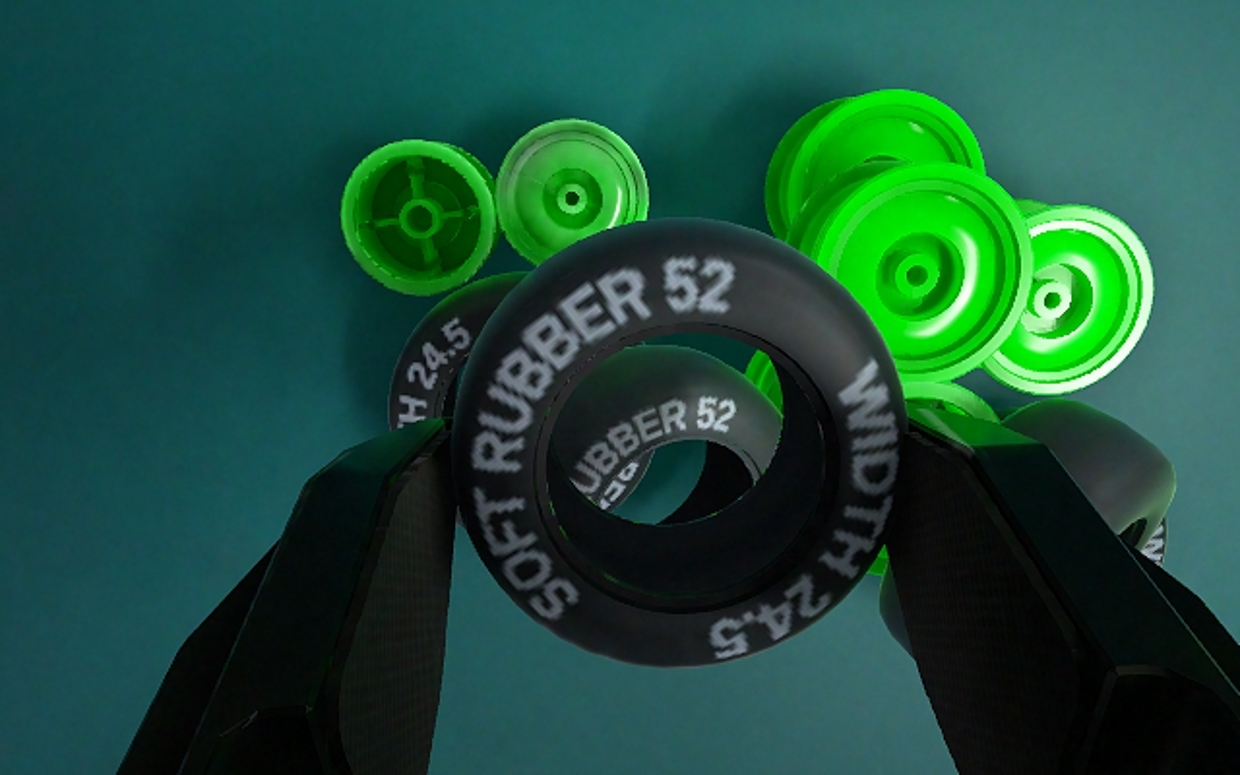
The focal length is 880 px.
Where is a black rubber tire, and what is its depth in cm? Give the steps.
Pixel: (764, 291)
Endpoints: (653, 668), (703, 218)
Span in pixels = √((703 - 653)² + (668 - 218)²) = 453 px
Physical span ≈ 4.8 cm
Depth = focal length · physical span / span in pixels = 880 · 4.8 / 453 = 9.3 cm
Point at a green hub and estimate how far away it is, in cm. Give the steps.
Pixel: (415, 202)
Endpoints: (421, 139), (421, 296)
Span in pixels = 296 - 139 = 157 px
Physical span ≈ 2.7 cm
Depth = focal length · physical span / span in pixels = 880 · 2.7 / 157 = 15.1 cm
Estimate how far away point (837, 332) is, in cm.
8.7
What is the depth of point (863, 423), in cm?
8.9
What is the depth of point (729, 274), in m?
0.09
